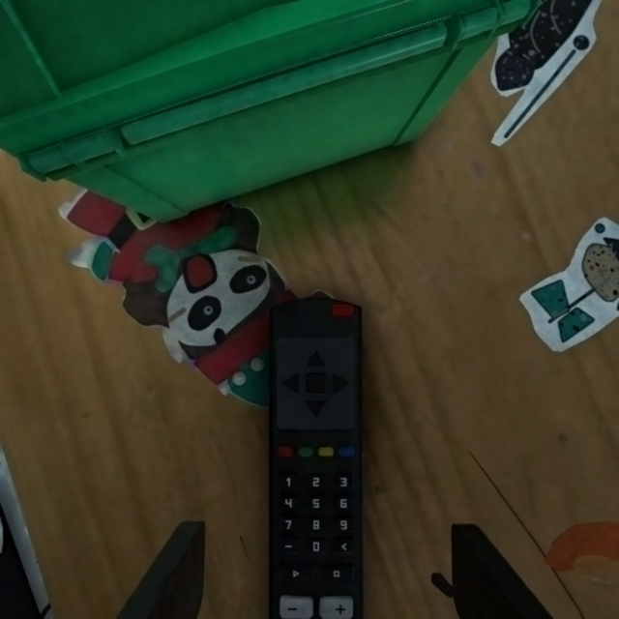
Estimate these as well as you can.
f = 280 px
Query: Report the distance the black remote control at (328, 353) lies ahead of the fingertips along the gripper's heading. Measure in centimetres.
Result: That'd be 2.6cm.
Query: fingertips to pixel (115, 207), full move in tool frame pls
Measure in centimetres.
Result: Head 9.4cm to the left, 11.7cm up and 4.4cm forward.
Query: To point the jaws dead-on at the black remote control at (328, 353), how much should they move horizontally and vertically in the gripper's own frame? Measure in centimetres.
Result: The alignment correction needed for the black remote control at (328, 353) in the end effector's frame is 0.4cm to the right and 5.1cm up.
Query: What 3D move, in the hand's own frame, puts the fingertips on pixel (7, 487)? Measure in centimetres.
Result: The fingertips will meet pixel (7, 487) after a gripper-frame move of 31.9cm to the left, 10.5cm down and 22.2cm forward.
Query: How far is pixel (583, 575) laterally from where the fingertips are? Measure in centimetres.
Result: Estimate: 11.3cm to the right.
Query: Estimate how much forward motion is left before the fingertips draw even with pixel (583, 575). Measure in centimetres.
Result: Approximately 4.4cm.
